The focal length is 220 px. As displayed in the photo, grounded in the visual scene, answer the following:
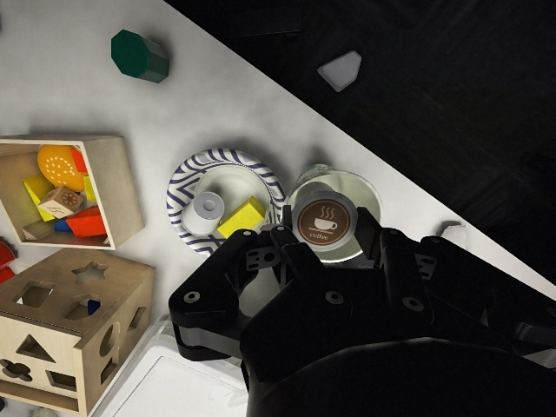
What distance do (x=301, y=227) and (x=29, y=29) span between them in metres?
0.372

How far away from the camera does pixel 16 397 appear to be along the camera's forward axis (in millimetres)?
274

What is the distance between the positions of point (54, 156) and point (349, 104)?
36.90 inches

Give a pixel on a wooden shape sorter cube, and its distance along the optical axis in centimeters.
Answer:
(50, 352), 25.3 centimeters

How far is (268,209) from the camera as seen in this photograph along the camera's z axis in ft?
0.994

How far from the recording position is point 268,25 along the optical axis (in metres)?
0.753

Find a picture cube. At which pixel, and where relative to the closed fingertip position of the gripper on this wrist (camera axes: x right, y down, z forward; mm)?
(60, 201), offset (-317, -15, 111)

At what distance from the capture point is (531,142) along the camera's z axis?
93.5 centimetres

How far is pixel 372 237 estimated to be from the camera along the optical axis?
0.441ft

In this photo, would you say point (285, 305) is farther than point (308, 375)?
Yes

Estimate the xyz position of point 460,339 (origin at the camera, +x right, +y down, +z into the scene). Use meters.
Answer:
(0.055, 0.040, 0.068)

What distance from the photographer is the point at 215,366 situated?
23.9 cm

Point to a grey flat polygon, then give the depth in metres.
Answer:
(351, 63), 0.821 metres

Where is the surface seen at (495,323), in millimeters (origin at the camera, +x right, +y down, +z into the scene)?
(76, 40, 79)

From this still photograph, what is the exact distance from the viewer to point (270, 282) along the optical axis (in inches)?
9.06

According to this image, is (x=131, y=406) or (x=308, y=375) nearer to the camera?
(x=308, y=375)

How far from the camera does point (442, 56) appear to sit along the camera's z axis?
2.758 ft

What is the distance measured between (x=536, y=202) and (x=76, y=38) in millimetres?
1614

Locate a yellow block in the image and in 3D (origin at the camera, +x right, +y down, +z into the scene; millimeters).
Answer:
[241, 215], at (-47, 8, 278)

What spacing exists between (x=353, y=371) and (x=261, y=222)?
0.276m

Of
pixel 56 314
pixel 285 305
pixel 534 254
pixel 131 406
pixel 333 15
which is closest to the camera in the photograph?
pixel 285 305

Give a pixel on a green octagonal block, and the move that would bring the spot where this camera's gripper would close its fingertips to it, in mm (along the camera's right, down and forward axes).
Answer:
(151, 66), offset (-160, -148, 47)
